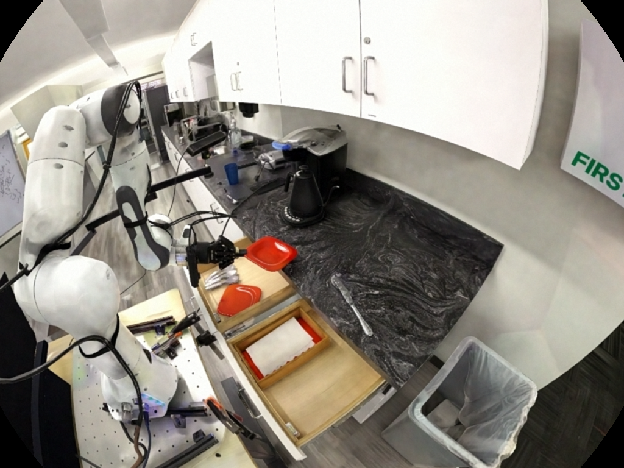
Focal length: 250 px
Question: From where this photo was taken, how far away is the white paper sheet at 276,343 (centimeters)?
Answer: It's 73.3 cm away.

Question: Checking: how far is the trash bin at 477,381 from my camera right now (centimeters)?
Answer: Close to 65.0 cm.

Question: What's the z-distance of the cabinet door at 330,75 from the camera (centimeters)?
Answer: 65.6 cm.

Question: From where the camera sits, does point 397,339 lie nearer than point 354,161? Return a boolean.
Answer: true

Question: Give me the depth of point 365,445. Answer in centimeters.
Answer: I'd estimate 92.7 cm.

